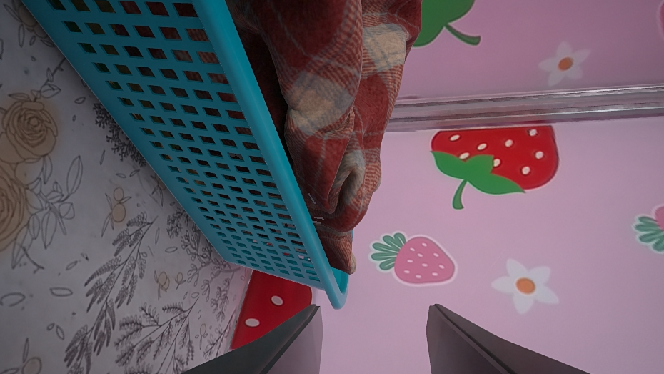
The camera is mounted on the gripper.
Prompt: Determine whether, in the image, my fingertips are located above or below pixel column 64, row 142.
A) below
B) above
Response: A)

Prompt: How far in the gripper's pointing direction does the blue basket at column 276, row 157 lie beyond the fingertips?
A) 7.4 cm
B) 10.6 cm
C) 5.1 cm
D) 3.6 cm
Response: B)

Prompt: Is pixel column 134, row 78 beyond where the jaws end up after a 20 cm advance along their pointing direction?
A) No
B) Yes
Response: A)

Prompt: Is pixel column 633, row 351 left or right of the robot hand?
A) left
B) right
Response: B)

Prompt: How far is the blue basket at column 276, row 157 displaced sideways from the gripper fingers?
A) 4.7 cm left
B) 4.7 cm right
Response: A)

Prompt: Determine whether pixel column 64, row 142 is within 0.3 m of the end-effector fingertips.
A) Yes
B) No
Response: A)

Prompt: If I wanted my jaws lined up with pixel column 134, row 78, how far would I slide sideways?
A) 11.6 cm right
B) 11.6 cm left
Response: B)

